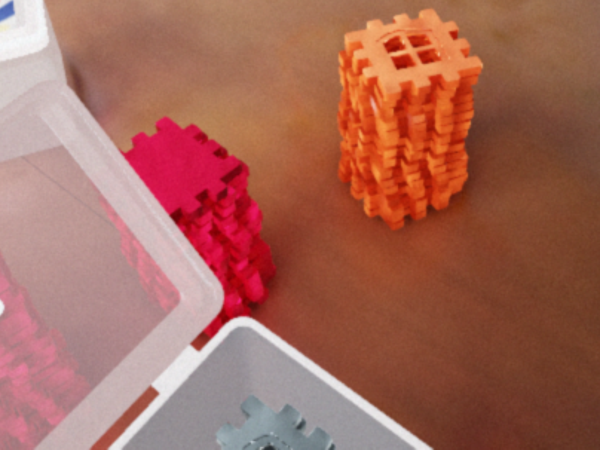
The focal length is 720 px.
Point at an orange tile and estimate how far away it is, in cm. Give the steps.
Location: (449, 64)
Opposite edges: (356, 66), (467, 42)
Size in pixels = √((467 − 356)² + (66 − 42)²) = 114 px
Real size ≈ 5.4 cm
Depth = focal length × real size ÷ size in pixels = 720 × 5.4 ÷ 114 = 34.1 cm
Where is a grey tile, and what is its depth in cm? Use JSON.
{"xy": [281, 434], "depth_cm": 26.5}
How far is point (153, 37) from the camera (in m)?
0.52
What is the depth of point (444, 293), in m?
0.36
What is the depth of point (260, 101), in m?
0.47
